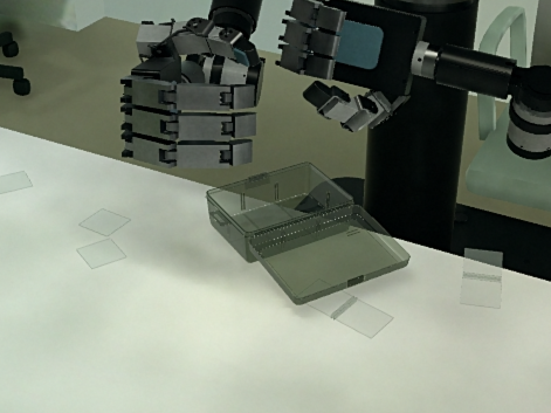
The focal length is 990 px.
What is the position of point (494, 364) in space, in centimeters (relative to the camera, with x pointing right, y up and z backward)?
(23.9, -17.2, -107.6)

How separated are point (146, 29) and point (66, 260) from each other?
0.304 meters

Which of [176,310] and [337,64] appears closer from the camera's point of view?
[176,310]

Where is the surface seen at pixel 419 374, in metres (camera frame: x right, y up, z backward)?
(0.155, -0.181, -1.062)

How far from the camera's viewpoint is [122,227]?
1.306 metres

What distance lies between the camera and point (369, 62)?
4.067 ft

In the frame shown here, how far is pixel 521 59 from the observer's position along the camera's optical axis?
2.267 m

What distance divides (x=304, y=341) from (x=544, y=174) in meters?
0.994

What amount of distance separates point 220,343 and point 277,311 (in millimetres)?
85

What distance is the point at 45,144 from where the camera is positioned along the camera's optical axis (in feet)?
4.917

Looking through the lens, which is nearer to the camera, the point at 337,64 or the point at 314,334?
the point at 314,334

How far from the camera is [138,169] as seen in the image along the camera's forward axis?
1.436 metres

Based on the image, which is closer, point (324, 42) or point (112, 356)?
point (112, 356)

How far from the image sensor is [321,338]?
1.114 metres

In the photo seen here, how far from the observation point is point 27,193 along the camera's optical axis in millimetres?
1379

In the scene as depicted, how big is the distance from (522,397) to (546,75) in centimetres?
39.8

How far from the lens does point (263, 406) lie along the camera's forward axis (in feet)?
3.354

